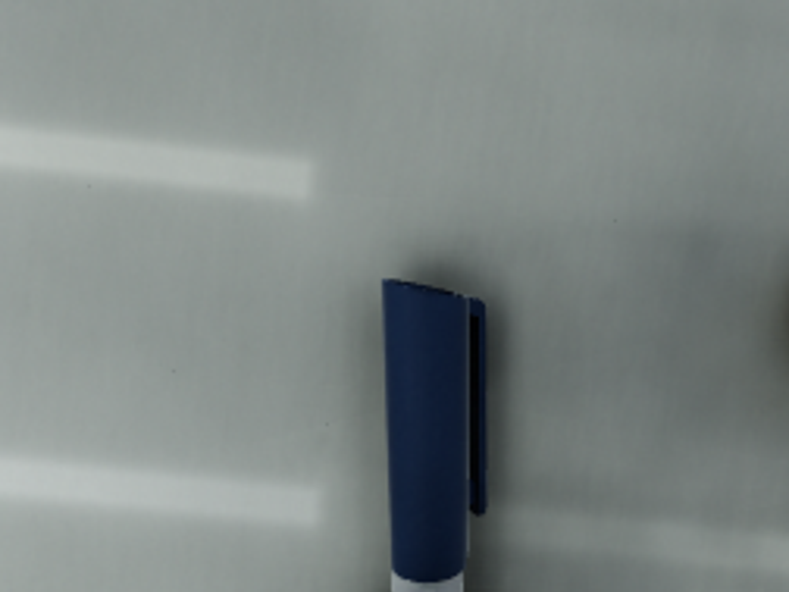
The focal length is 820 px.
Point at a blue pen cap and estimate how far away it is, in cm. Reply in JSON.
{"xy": [430, 436], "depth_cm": 11.0}
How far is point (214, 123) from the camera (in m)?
0.117
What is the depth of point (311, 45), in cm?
11.5
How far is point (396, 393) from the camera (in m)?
0.110
